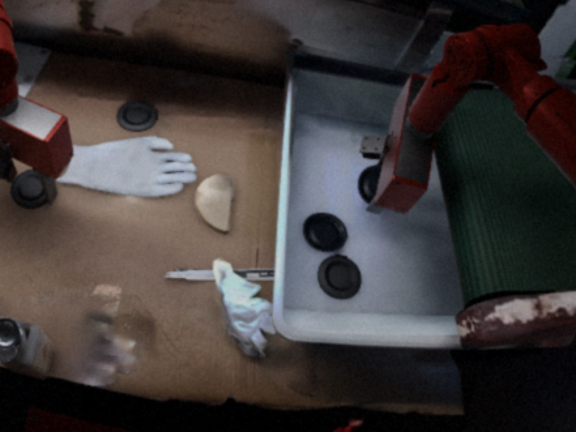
Estimate how far from the lens the white cotton glove at (146,171) is. I need it in cm.
Around 71.7 centimeters

Estimate how far from the lens the dispenser bottle at (8,339) is. I need it in cm.
Around 46.0 centimeters

Estimate how far from the lens the shallow round container at (335,276) is. I need it in cm.
Around 70.0 centimeters

Estimate how far from the lens the white cloth at (240,309) is. I need it in cm.
Around 60.8 centimeters

